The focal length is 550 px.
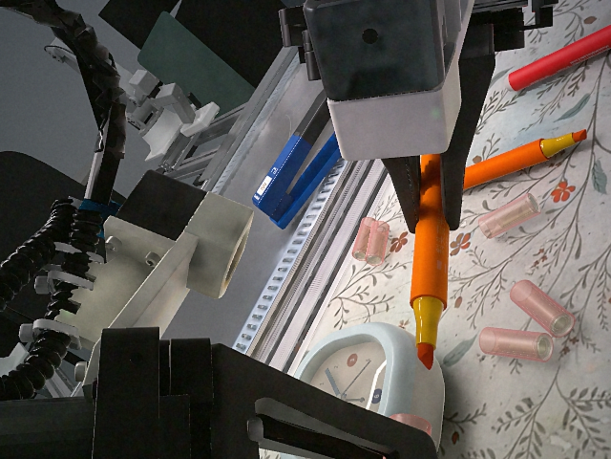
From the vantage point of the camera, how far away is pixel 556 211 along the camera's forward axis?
333mm

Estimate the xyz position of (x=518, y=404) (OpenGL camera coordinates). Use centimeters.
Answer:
(10.8, -8.8, -27.9)

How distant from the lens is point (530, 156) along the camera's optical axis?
1.179 ft

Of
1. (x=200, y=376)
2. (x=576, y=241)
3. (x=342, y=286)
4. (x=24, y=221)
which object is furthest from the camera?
(x=24, y=221)

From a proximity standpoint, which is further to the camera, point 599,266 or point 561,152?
point 561,152

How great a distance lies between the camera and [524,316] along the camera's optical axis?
307mm

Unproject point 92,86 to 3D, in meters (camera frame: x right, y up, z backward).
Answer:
(-0.073, 0.049, -0.188)

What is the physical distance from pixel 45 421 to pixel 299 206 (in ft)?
1.545

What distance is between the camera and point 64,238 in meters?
0.196

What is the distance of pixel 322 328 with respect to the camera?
0.448 m

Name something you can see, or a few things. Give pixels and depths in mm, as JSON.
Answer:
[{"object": "red pen", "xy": [586, 50], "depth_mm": 380}, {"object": "orange pen", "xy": [437, 235], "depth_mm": 236}, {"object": "pink pen cap", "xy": [378, 233], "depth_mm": 439}]

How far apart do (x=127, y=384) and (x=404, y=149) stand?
92 mm

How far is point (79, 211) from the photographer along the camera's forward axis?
0.197 m

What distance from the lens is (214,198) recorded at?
0.698 ft

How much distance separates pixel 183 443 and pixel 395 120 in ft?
0.309

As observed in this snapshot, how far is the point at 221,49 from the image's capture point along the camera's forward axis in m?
1.398

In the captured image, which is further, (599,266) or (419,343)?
(599,266)

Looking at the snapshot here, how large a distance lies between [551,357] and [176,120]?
1.070 m
